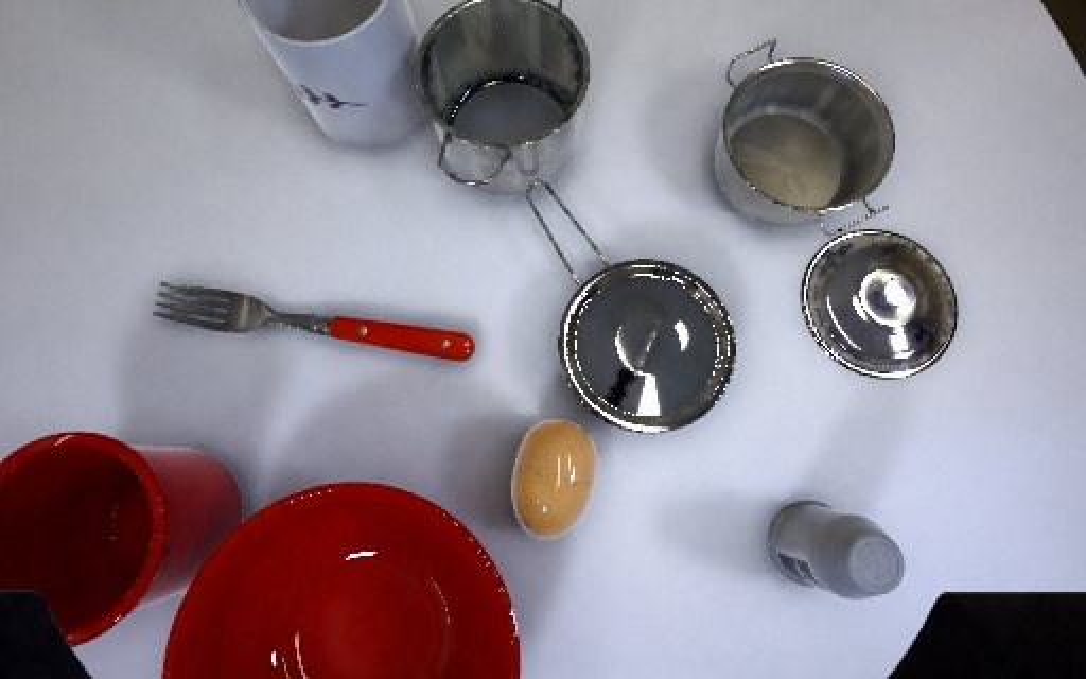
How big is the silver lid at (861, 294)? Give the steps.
True size ≈ 9.6 cm
Opposite edges: (806, 267), (952, 340)
Size in the image = √((952 - 806)² + (340 - 267)²) = 163 px
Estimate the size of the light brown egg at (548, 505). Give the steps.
True size ≈ 3.8 cm
Opposite edges: (511, 498), (583, 513)
Size in the image = √((583 - 511)² + (513 - 498)²) = 74 px
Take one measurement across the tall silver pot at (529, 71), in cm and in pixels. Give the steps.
True size ≈ 8.8 cm
Opposite edges: (419, 98), (583, 98)
Size in the image = 583 - 419 = 164 px
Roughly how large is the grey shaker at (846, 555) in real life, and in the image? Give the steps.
True size ≈ 7.5 cm
Opposite edges: (768, 529), (903, 574)
Size in the image = √((903 - 768)² + (574 - 529)²) = 142 px
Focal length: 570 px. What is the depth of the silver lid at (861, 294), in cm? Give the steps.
Depth = focal length · true size / size in the image = 570 · 9.6 / 163 = 33.6 cm
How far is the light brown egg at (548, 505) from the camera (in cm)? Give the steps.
Depth = focal length · true size / size in the image = 570 · 3.8 / 74 = 29.3 cm
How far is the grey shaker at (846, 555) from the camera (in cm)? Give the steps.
Depth = focal length · true size / size in the image = 570 · 7.5 / 142 = 30.1 cm
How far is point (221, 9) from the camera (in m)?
0.40
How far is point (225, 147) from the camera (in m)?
0.38
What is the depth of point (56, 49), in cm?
39.4
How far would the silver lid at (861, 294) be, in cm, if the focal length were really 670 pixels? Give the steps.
Depth = focal length · true size / size in the image = 670 · 9.6 / 163 = 39.5 cm
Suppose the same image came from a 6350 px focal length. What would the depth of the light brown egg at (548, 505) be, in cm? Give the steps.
Depth = focal length · true size / size in the image = 6350 · 3.8 / 74 = 326.1 cm
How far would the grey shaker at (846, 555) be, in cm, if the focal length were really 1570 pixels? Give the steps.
Depth = focal length · true size / size in the image = 1570 · 7.5 / 142 = 82.9 cm
